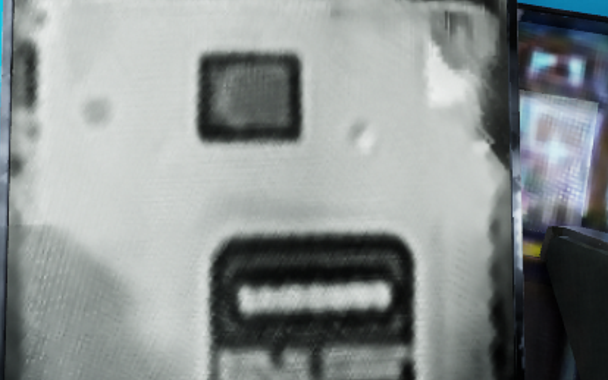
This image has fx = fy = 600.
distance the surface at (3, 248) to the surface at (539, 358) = 8cm
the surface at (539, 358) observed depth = 9cm
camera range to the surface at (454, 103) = 9cm
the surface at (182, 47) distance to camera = 9cm
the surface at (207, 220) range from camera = 8cm
